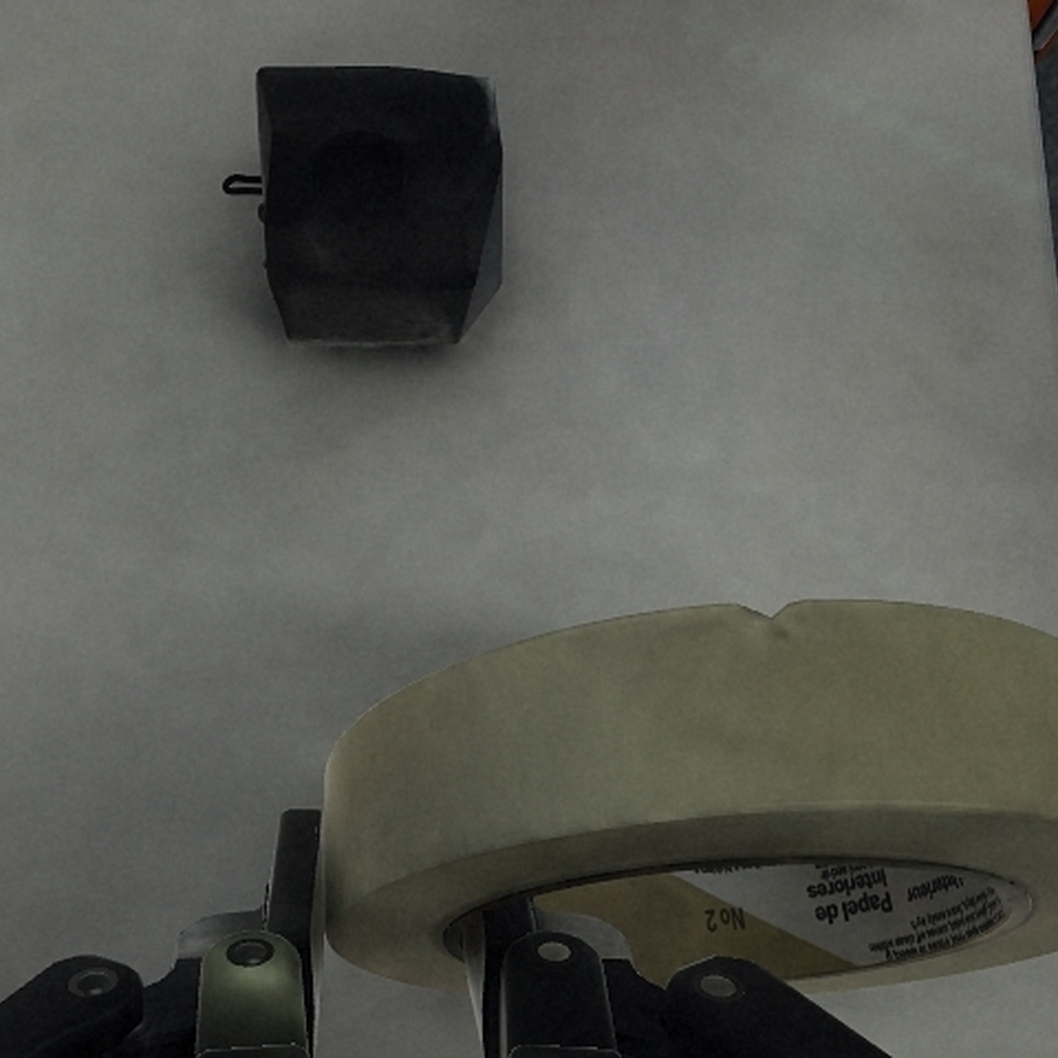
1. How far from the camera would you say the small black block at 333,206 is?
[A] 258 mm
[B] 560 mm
A
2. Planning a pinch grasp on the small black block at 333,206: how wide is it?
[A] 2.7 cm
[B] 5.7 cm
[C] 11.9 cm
B
